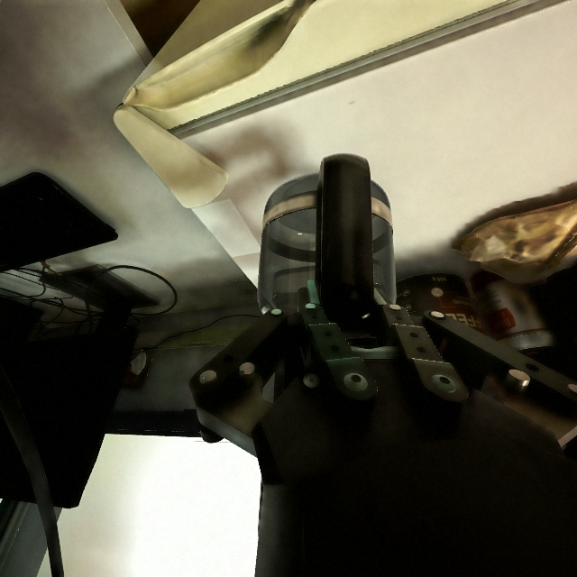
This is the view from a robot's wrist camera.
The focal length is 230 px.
Lateral offset direction of the crumpled brown bag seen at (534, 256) relative to the TCP: left or right?
1: left
2: right
2
How far must the jaws travel forward to reach the level of the crumpled brown bag?
1: 14 cm
2: 6 cm
3: 9 cm
4: 4 cm
1
